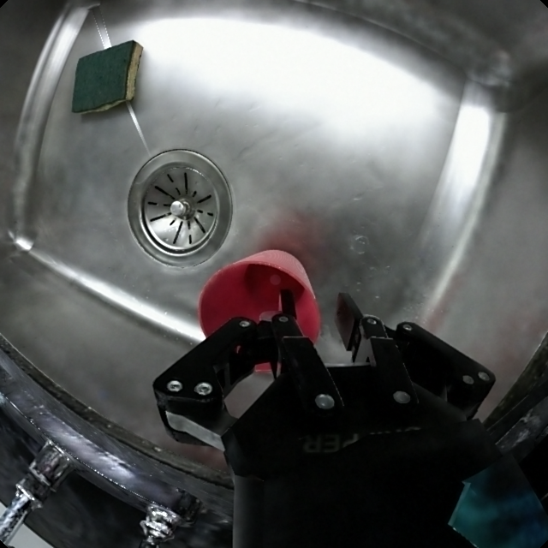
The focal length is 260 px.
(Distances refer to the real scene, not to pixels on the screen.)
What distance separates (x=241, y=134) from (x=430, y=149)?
165mm

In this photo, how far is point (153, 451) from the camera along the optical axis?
138mm

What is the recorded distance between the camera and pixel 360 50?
0.534 ft

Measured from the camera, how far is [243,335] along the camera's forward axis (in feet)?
0.36

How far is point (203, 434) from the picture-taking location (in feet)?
0.24

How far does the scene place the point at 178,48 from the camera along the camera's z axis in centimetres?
17.8

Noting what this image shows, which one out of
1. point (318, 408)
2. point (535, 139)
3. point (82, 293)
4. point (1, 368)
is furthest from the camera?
point (82, 293)

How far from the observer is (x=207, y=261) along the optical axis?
0.802ft

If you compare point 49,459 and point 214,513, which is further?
point 214,513

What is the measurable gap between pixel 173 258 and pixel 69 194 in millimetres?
161

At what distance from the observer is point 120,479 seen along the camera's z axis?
5.07 inches

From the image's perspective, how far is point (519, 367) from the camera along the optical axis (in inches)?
3.93

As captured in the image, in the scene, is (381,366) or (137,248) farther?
(137,248)

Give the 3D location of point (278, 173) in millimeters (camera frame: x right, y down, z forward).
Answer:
(4, -85, 211)

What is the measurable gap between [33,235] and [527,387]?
522 mm

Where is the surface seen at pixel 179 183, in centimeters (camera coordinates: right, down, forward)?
(-9.5, -9.0, 24.1)

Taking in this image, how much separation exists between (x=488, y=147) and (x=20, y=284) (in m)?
0.51
